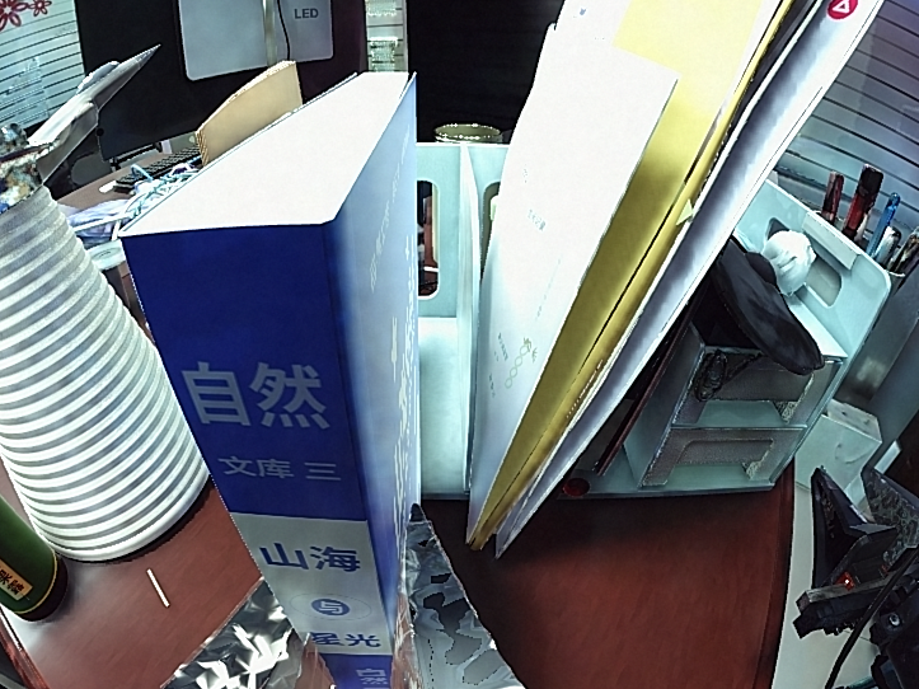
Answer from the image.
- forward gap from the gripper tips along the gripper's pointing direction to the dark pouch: 12 centimetres
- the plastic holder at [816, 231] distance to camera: 24 centimetres
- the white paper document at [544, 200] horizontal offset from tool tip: Right: 6 centimetres
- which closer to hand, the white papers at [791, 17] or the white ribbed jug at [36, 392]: The white papers
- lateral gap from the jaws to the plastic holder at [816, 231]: Right: 27 centimetres
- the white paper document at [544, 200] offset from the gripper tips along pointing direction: 11 centimetres
